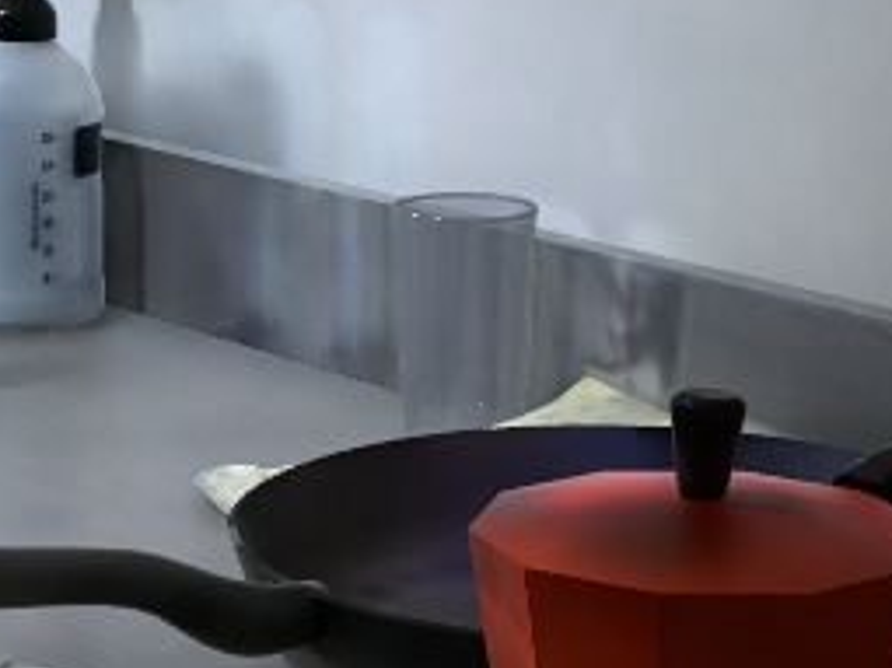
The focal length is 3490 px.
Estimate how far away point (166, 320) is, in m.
2.021
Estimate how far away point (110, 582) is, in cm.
124.5
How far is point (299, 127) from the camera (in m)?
1.927
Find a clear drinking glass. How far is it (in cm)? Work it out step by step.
Position in the image: (442, 327)
Edges: (396, 314), (530, 314)
Span in pixels = 530 - 396 = 134 px
Physical span ~ 6.6 cm
Distance = focal length * physical span / span in pixels = 3490 * 6.6 / 134 = 171.9 cm
